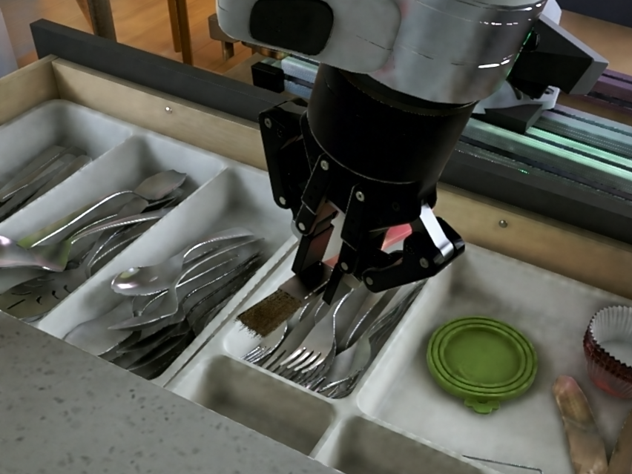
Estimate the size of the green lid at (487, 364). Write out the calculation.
True span ≈ 9.6 cm
Edges: (439, 327), (523, 392)
Span in pixels = √((523 - 439)² + (392 - 327)²) = 106 px
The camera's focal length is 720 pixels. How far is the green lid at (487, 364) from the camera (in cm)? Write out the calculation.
Depth = focal length × true span / span in pixels = 720 × 9.6 / 106 = 65.2 cm
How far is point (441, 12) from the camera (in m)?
0.263
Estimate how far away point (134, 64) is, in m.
0.758
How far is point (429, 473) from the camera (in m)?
0.520
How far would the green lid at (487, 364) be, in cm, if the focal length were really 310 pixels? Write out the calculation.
Depth = focal length × true span / span in pixels = 310 × 9.6 / 106 = 28.1 cm
